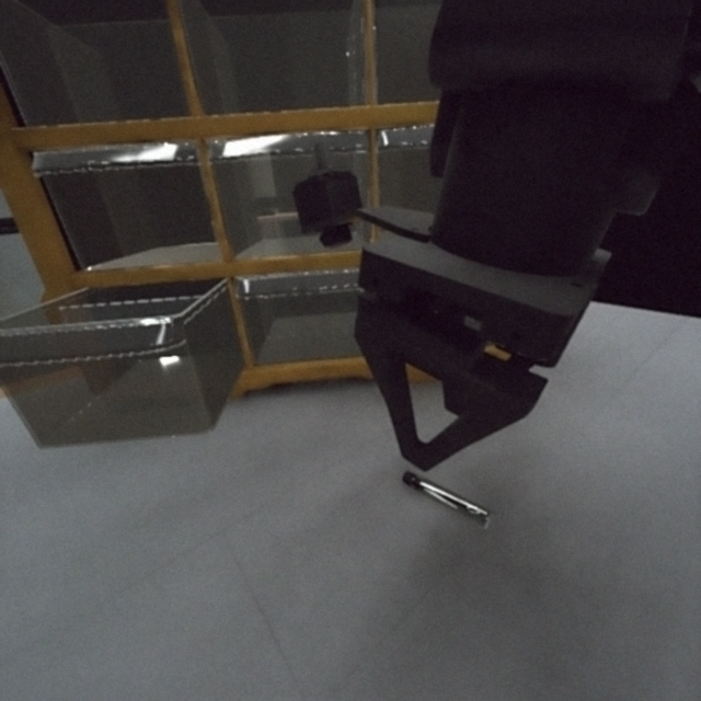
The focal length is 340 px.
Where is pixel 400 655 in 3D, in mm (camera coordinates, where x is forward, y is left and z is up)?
(128, -19, -116)

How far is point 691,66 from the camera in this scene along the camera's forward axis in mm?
81

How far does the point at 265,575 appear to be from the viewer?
159 millimetres

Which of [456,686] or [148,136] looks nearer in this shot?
[456,686]

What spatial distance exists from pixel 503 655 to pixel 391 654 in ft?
0.137

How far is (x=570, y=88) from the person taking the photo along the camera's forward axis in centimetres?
8.0

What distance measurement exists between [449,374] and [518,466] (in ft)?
0.468

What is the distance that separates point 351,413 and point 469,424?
0.537 feet

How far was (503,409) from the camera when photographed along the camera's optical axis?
0.334 feet

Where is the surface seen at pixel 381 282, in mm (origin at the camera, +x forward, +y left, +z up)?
(108, -10, 22)

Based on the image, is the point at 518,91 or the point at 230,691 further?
the point at 230,691

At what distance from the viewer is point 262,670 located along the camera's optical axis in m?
0.127

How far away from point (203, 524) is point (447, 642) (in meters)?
0.134

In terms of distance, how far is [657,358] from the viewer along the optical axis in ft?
1.066

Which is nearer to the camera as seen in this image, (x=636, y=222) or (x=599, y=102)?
(x=599, y=102)

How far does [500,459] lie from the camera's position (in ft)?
0.715

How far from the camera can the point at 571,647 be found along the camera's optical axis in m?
0.127

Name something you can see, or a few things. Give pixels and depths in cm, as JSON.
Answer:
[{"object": "small clear vial", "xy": [456, 503], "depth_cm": 18.0}]
